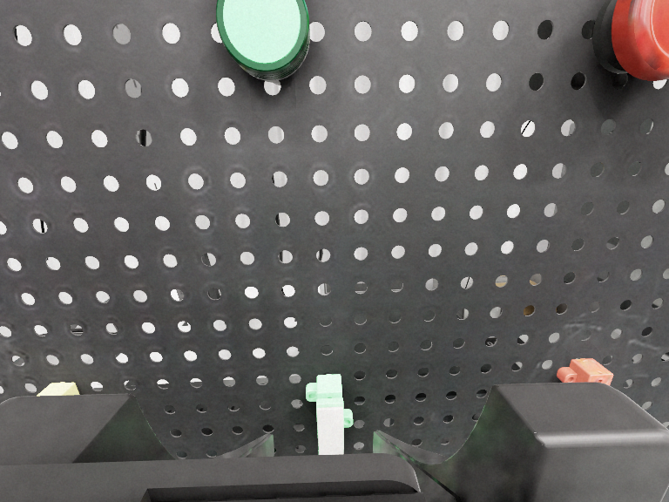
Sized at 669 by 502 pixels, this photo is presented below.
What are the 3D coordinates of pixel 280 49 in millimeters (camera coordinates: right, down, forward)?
(-17, -62, 92)

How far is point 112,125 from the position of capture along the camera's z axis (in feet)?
0.353

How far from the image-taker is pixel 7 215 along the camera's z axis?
11.7cm

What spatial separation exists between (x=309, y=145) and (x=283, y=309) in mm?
71

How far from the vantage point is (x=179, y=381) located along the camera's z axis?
145 mm

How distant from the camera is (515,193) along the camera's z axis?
0.402 feet

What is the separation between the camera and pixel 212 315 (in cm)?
13.4

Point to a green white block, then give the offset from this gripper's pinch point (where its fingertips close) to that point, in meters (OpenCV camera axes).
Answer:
(335,444), offset (0.006, 0.001, -0.001)

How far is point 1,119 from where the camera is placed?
0.347 ft

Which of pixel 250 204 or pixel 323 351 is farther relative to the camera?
pixel 323 351

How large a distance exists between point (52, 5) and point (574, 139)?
18.9 centimetres

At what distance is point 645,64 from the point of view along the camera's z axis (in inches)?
3.65

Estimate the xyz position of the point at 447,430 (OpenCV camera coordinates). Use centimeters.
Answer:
(6.2, 9.8, 16.3)

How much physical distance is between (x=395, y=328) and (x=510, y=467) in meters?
0.098

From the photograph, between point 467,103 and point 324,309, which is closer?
point 467,103

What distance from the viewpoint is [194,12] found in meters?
0.098

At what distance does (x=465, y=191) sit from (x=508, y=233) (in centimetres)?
2.8

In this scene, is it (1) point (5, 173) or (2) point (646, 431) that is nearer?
(2) point (646, 431)
